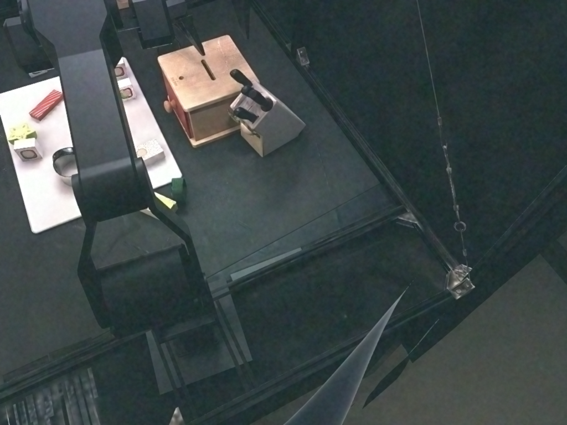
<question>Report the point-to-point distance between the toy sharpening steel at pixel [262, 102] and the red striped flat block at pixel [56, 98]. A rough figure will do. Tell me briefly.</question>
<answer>Straight line: 0.46 m.</answer>
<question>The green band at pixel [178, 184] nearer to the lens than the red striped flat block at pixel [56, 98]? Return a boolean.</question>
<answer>True</answer>
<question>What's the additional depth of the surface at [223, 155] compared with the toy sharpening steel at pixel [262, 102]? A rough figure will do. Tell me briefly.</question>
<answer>The surface at [223, 155] is farther by 0.13 m.</answer>
